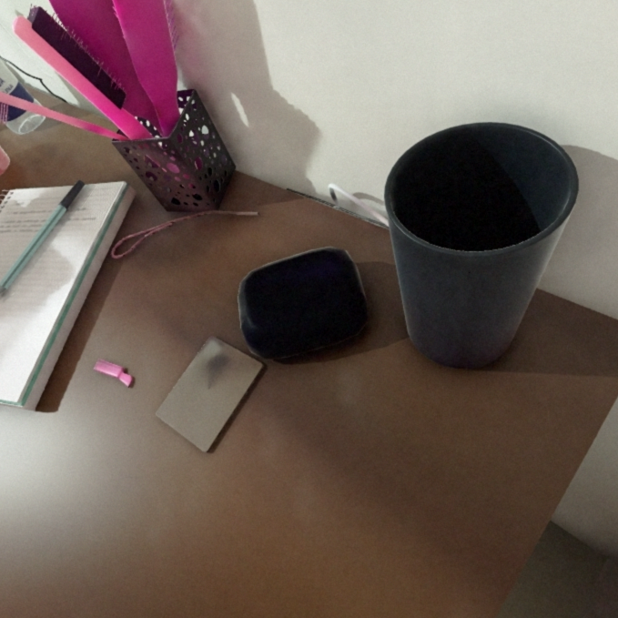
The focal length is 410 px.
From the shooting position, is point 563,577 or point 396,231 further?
point 563,577

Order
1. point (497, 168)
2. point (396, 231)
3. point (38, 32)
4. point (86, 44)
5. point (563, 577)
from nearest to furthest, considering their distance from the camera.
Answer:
point (396, 231) < point (497, 168) < point (38, 32) < point (86, 44) < point (563, 577)

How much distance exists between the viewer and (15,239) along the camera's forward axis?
0.50 meters

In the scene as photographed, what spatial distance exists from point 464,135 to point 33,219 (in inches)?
20.42

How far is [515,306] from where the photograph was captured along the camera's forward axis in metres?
0.23

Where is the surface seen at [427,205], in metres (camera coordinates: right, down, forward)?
(0.074, -0.065, 0.260)

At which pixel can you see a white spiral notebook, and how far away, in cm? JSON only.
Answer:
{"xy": [21, 339], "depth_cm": 41.0}

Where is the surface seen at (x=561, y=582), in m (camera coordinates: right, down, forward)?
(0.486, 0.529, 0.815)

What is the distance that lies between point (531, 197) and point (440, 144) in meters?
0.06

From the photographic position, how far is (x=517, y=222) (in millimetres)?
253

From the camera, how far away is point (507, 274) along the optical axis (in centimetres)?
19.3

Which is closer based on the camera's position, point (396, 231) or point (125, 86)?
point (396, 231)

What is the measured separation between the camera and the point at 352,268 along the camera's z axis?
336mm

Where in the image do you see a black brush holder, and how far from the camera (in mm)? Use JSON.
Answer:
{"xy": [219, 173], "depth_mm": 455}

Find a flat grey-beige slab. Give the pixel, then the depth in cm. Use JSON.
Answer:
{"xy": [200, 410], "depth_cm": 34.2}

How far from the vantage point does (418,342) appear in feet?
1.00

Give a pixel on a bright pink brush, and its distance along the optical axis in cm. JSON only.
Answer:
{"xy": [86, 70], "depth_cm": 32.6}

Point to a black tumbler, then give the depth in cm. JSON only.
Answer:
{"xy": [474, 281], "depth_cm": 19.8}

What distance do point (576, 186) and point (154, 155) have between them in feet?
1.17

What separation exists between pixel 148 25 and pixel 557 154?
11.50 inches

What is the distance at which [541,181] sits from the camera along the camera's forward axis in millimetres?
217

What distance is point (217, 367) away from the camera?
0.36 meters
